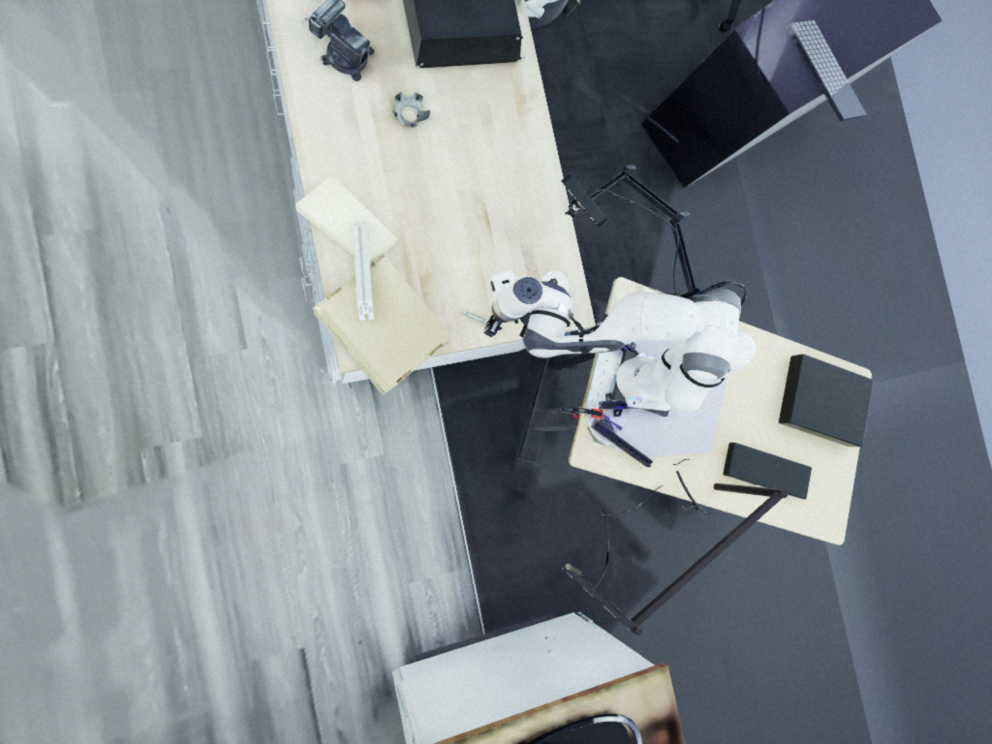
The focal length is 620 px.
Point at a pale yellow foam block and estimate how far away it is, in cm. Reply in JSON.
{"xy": [326, 216], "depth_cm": 177.2}
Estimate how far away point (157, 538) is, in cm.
240.3
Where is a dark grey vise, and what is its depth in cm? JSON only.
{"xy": [323, 21], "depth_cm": 172.7}
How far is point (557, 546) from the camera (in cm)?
281.0
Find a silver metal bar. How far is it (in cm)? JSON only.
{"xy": [362, 263], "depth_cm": 172.7}
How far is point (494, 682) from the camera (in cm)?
215.2
